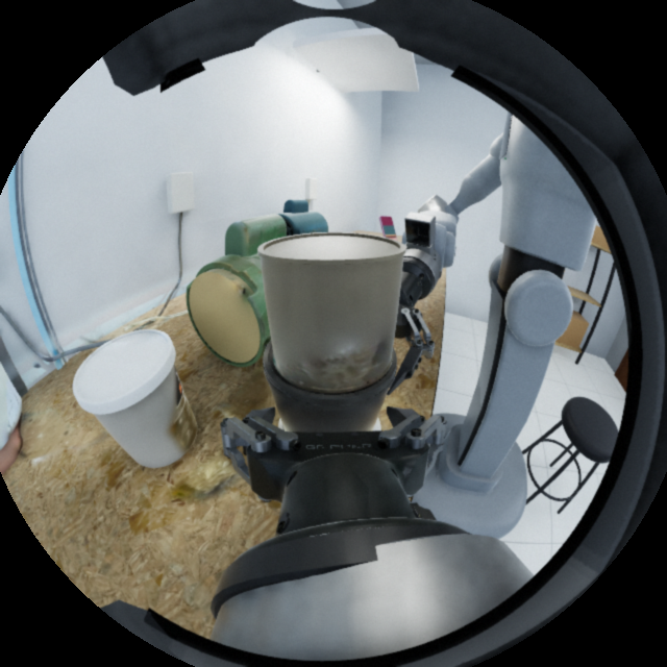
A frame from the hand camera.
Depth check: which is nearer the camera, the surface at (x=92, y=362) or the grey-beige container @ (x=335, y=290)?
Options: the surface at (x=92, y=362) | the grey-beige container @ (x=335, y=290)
the grey-beige container @ (x=335, y=290)

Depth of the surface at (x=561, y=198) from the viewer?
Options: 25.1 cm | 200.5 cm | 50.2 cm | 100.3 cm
25.1 cm

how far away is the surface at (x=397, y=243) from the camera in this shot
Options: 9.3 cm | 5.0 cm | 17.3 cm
17.3 cm

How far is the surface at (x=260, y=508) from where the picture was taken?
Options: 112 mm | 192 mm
192 mm

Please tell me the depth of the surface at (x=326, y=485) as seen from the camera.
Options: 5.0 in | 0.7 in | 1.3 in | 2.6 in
2.6 in

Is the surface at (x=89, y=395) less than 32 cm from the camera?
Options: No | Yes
Yes

